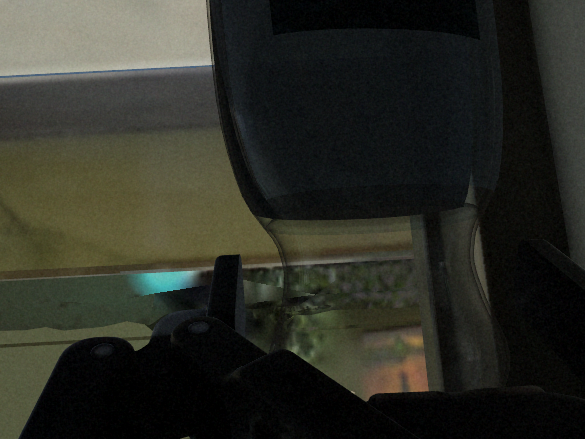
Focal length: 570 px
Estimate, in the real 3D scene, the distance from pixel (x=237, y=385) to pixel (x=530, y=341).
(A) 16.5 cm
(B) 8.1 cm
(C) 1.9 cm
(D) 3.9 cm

A

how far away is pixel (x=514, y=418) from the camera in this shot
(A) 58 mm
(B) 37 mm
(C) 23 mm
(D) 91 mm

D

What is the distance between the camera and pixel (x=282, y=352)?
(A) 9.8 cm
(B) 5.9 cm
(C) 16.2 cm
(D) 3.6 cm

A

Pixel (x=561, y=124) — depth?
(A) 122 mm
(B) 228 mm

B

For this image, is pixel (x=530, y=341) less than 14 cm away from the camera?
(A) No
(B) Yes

A

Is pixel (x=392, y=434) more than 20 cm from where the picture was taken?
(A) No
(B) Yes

A

